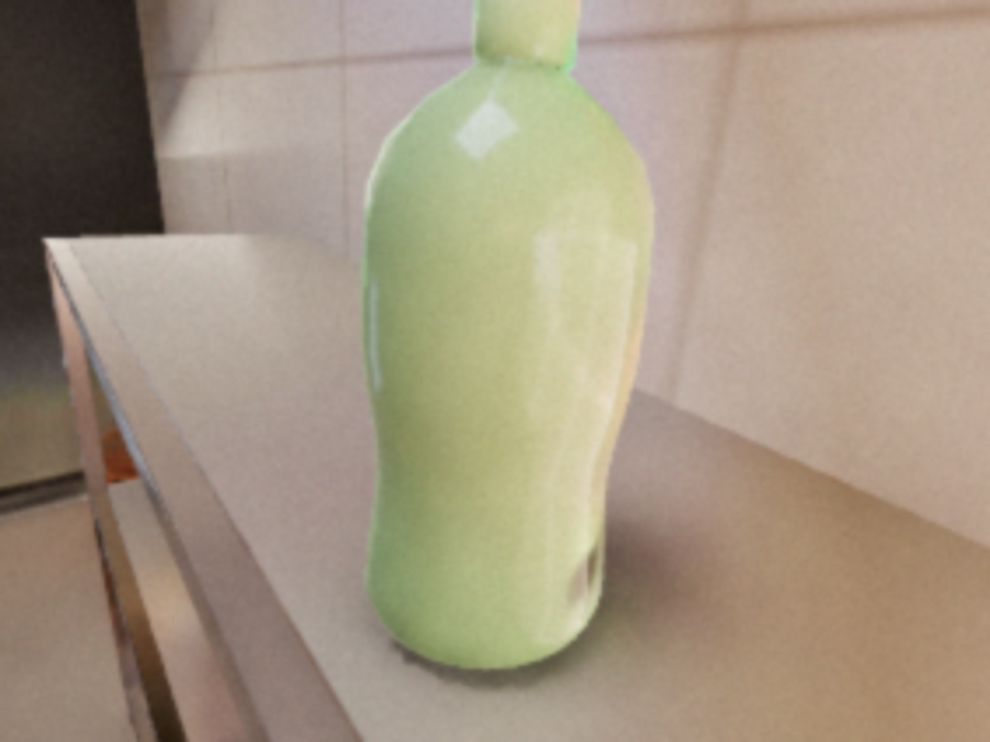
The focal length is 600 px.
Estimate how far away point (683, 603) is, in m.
0.265
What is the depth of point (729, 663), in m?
0.236
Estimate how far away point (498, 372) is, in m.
0.170
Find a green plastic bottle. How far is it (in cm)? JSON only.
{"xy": [526, 372], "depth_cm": 17.1}
